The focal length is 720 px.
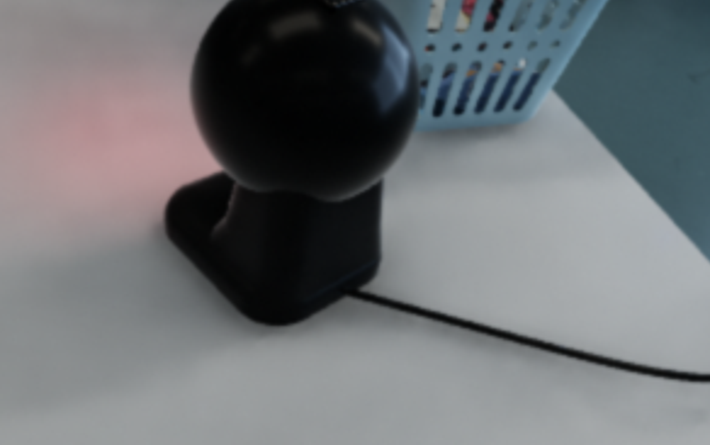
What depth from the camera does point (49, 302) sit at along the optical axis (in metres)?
0.33

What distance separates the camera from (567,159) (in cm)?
48.6

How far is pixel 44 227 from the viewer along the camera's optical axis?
366mm

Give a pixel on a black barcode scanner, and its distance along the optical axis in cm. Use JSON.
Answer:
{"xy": [300, 57], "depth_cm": 26.8}

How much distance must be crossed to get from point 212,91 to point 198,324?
4.38 inches

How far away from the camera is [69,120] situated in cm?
43.4

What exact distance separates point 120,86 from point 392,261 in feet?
0.71

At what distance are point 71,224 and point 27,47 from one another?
0.580ft

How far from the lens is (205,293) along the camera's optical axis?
34.9cm

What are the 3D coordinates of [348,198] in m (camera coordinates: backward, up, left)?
(-0.318, 0.011, 0.002)

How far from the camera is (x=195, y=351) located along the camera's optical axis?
0.32 metres

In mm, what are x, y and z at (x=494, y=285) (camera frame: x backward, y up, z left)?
(-382, -34, -75)

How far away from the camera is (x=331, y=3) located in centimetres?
27.3

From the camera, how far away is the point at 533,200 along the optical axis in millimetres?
445
